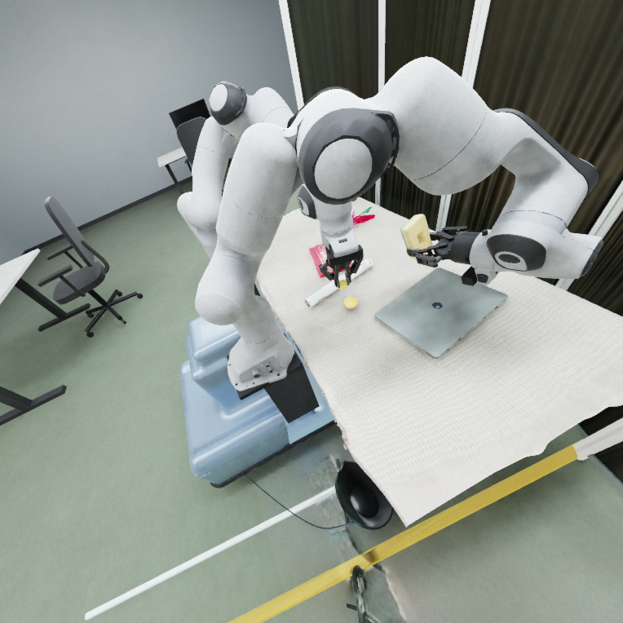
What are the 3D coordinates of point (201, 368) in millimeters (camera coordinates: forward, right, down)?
(861, -426, 211)

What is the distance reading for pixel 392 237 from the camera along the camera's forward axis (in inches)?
43.83

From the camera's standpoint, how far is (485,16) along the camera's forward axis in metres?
0.855

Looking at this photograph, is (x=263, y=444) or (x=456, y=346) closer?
(x=456, y=346)

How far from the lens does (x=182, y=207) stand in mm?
846

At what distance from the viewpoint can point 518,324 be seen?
2.469ft

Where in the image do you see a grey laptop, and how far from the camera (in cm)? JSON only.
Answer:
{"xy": [435, 328], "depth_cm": 76.3}

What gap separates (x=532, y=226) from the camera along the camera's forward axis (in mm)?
479

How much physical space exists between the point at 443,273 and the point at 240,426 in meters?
0.949

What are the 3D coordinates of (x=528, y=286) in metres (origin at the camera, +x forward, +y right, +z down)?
(0.831, 0.602, -0.070)

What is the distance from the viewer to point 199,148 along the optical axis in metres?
0.778

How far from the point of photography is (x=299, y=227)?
1.327 m

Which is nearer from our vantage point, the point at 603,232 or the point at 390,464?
the point at 390,464

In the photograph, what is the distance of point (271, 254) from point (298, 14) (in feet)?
3.492

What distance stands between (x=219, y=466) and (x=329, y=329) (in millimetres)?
716

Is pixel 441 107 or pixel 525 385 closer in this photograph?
pixel 441 107

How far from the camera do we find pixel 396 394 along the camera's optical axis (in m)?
0.666

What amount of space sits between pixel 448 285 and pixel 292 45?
135.4 centimetres
